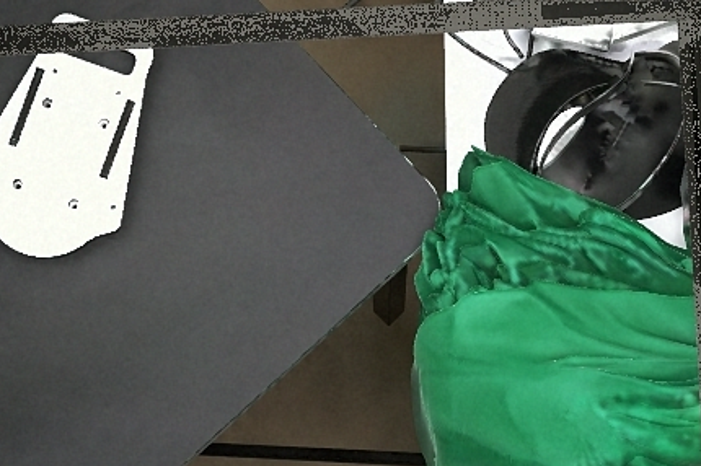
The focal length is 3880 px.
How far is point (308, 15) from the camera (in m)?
2.522
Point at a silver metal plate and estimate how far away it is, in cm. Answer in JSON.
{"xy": [70, 150], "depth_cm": 447.6}
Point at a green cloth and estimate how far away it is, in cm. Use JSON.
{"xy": [538, 339], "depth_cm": 431.7}
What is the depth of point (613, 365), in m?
4.271
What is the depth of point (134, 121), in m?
4.480
